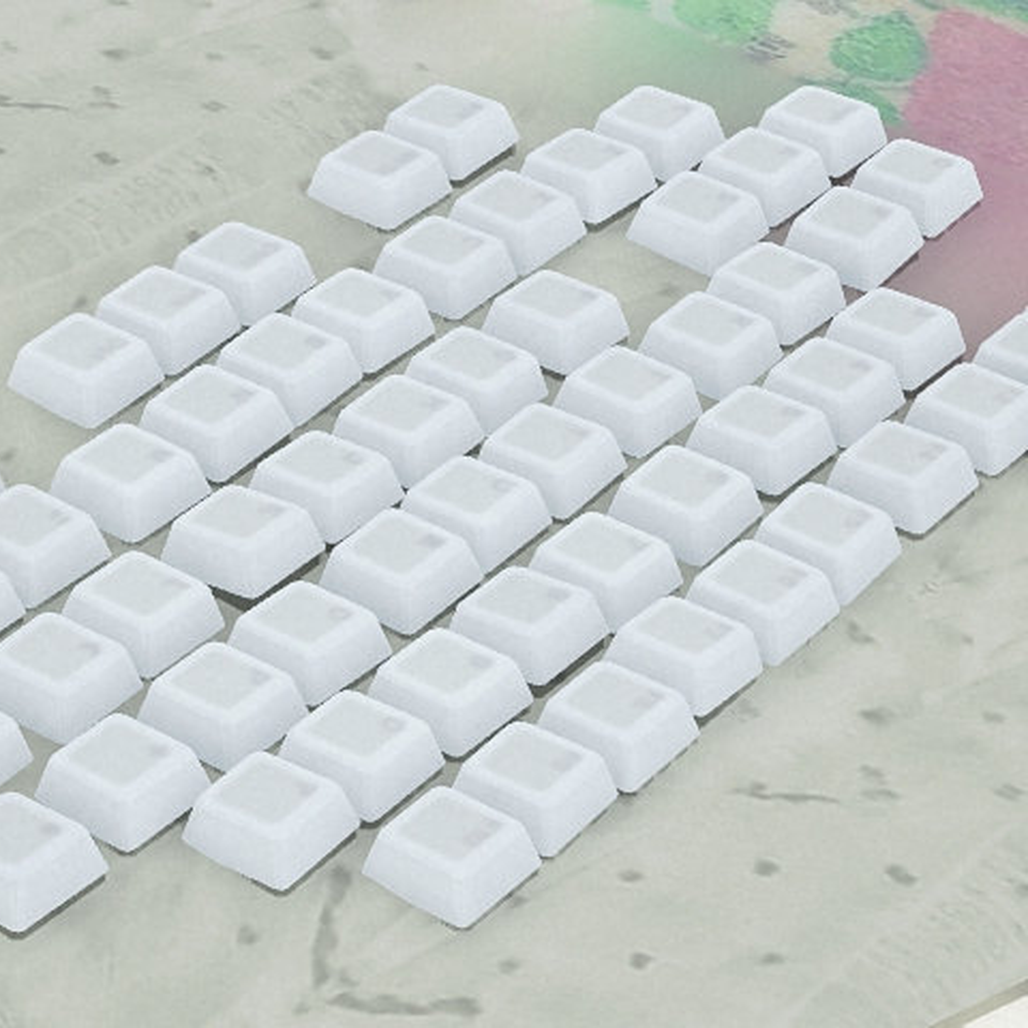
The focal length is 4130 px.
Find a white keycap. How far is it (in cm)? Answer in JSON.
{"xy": [78, 382], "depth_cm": 55.8}
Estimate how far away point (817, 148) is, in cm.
62.4
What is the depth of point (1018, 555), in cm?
55.5
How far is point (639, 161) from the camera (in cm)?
61.3
